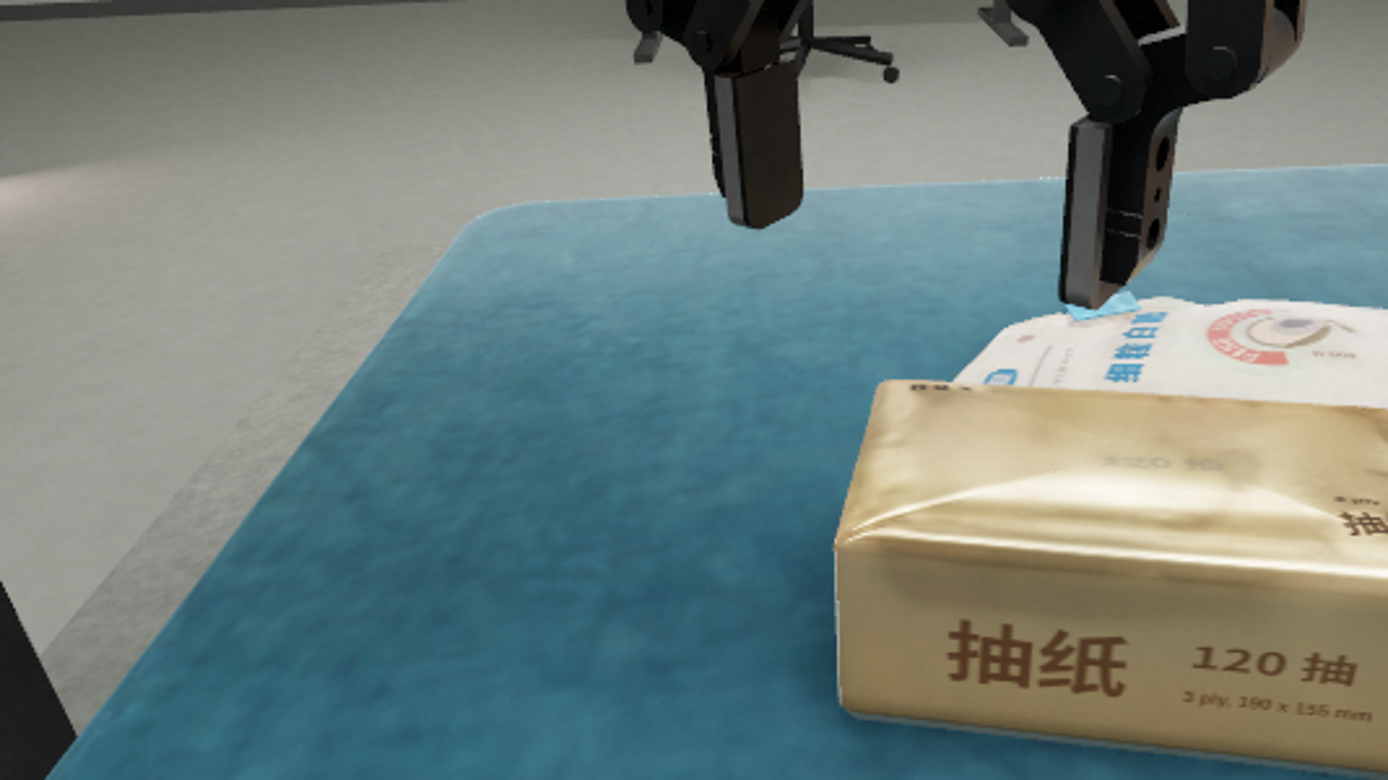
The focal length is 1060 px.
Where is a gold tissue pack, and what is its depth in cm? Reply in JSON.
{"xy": [957, 604], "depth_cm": 27.7}
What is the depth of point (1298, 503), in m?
0.27
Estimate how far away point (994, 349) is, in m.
0.49
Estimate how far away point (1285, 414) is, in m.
0.31
